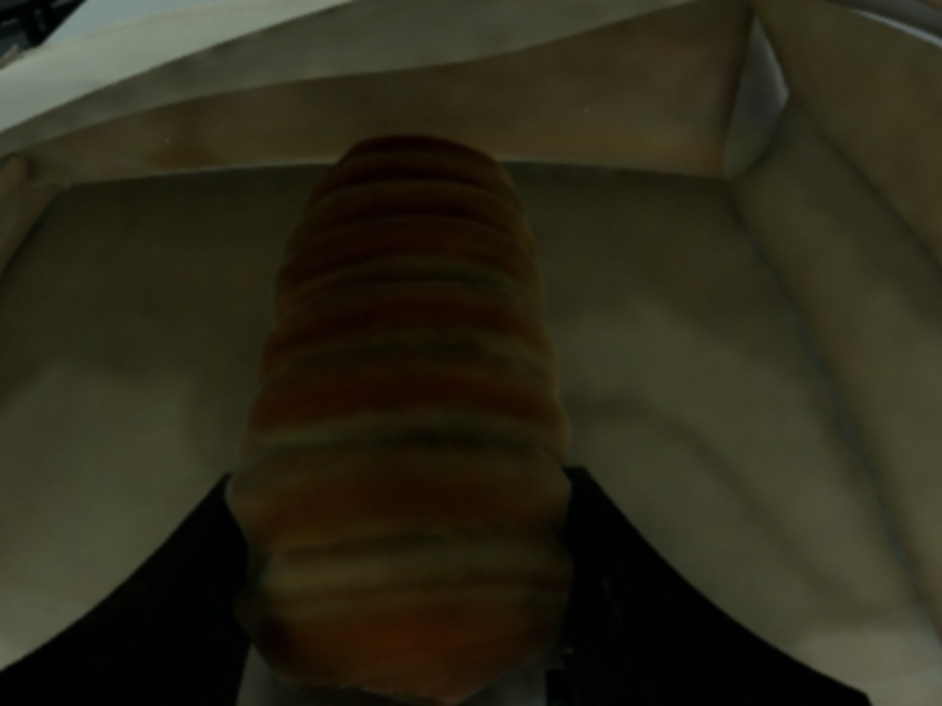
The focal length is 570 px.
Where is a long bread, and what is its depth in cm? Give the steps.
Position in the image: (401, 246)
Endpoints: (243, 426), (568, 420)
Size in pixels = √((568 - 243)² + (426 - 420)²) = 325 px
True size ≈ 5.8 cm
Depth = focal length × true size / size in pixels = 570 × 5.8 / 325 = 10.2 cm
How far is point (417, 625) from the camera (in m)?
0.07
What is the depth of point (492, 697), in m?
0.09
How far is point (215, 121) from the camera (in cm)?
17.9
